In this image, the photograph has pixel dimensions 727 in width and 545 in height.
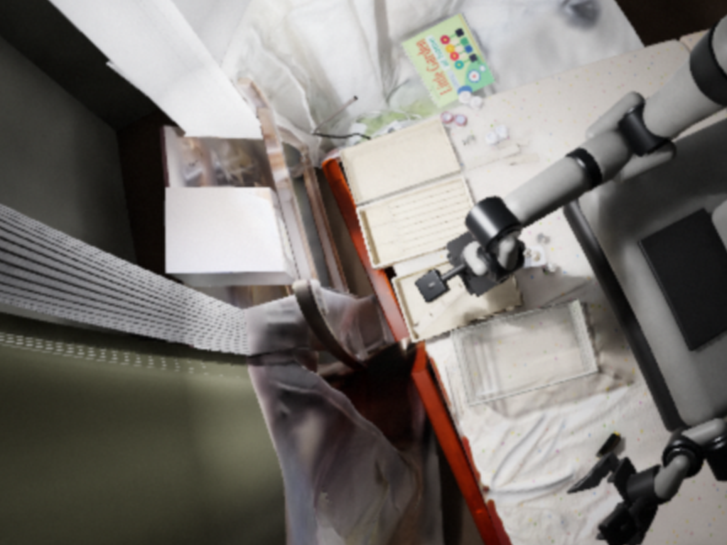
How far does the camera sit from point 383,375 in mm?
1028

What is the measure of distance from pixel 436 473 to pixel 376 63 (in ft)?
3.048

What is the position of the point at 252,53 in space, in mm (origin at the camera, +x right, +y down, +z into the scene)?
(-196, -378, 831)

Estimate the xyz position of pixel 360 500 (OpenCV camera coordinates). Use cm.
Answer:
(-1.1, 47.3, 100.8)

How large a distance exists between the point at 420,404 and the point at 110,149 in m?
1.505

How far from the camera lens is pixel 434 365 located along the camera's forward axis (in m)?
0.963

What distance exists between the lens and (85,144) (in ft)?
5.219

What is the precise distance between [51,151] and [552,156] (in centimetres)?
140.5

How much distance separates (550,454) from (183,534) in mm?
709

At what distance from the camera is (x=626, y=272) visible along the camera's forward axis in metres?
0.764

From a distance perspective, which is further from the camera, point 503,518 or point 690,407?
point 503,518

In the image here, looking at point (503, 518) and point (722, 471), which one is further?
point (503, 518)

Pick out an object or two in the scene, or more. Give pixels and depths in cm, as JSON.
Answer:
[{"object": "beige ribbed tray", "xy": [387, 232], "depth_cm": 102.3}, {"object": "clear plastic case", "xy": [559, 329], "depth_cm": 85.9}, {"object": "green spiral book", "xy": [457, 53], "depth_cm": 111.2}, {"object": "beige plain tray", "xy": [393, 152], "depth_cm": 106.4}, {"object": "white storage box", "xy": [211, 228], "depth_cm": 73.0}]

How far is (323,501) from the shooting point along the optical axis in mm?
1012

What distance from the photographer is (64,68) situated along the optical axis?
4.749 ft

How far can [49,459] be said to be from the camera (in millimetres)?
294

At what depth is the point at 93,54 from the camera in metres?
1.455

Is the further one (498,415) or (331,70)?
(331,70)
